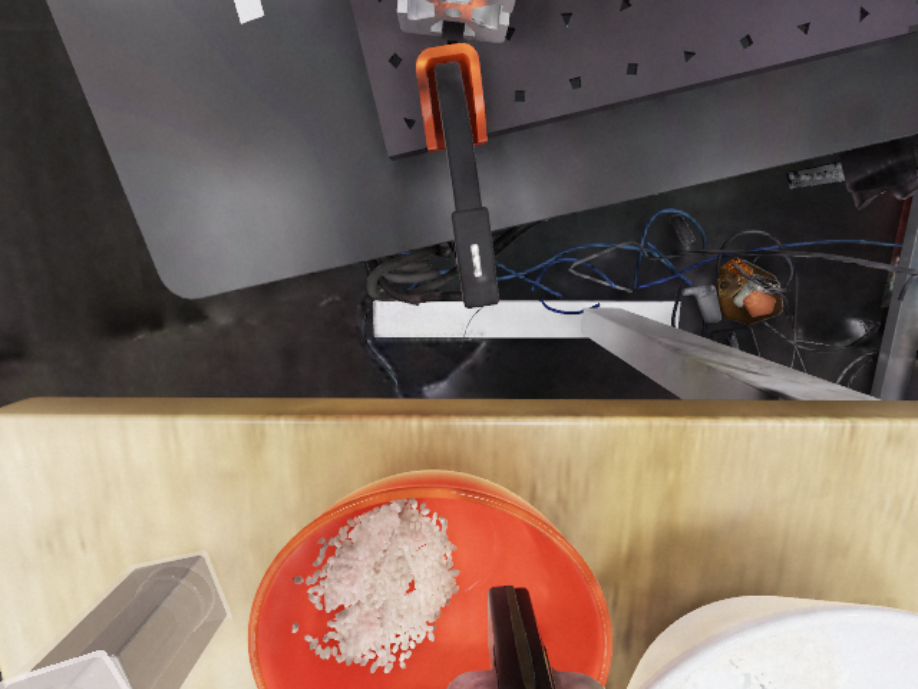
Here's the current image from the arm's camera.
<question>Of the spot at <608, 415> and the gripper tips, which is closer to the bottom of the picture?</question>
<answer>the gripper tips</answer>
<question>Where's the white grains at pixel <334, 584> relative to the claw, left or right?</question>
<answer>left</answer>
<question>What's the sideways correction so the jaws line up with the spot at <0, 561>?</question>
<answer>left: 21.1 cm</answer>
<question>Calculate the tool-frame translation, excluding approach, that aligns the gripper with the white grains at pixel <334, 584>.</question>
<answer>left: 6.1 cm; down: 1.3 cm</answer>
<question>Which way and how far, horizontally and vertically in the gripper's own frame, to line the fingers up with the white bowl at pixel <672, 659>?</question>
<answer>right: 5.5 cm; down: 2.5 cm</answer>
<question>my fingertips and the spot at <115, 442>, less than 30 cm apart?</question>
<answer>yes</answer>
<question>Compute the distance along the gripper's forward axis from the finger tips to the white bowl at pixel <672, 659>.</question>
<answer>1.3 cm</answer>
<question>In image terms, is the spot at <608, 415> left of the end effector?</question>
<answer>no</answer>
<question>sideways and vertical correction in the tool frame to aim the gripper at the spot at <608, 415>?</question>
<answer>right: 4.5 cm; up: 4.5 cm</answer>
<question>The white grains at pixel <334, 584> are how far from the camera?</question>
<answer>16.1 cm</answer>
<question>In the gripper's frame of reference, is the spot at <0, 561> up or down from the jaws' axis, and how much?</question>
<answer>down: 2.0 cm</answer>
